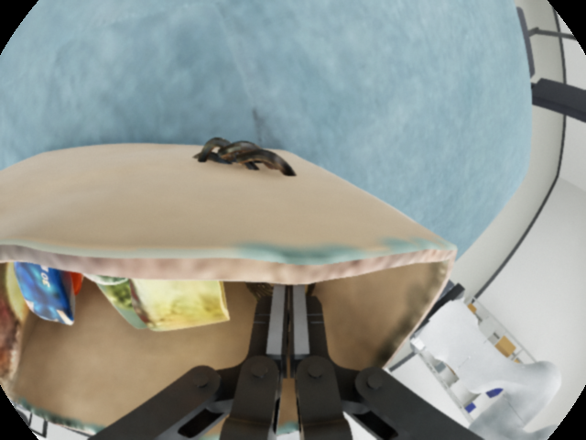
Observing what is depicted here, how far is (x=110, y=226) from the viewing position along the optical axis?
1.19 inches

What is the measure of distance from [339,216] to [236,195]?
0.027 meters

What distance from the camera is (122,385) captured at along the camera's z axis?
0.093 meters

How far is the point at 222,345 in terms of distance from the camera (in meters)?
0.147

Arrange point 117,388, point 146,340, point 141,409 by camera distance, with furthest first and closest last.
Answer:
point 146,340 > point 117,388 > point 141,409

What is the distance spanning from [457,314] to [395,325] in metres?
0.521

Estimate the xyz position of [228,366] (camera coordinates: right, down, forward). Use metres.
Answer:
(-0.044, 0.100, 0.132)

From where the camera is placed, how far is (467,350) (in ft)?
1.134

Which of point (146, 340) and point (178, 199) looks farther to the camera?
point (146, 340)

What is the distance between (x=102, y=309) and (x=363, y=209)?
0.686 ft

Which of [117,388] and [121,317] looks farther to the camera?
[121,317]

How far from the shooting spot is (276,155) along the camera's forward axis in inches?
3.38

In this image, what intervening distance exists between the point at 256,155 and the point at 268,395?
8.2 centimetres

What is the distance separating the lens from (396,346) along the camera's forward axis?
2.75 inches

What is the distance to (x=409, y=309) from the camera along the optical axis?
2.60 inches

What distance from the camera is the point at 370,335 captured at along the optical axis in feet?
0.271

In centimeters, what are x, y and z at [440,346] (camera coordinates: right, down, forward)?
(34.0, 29.0, 40.2)
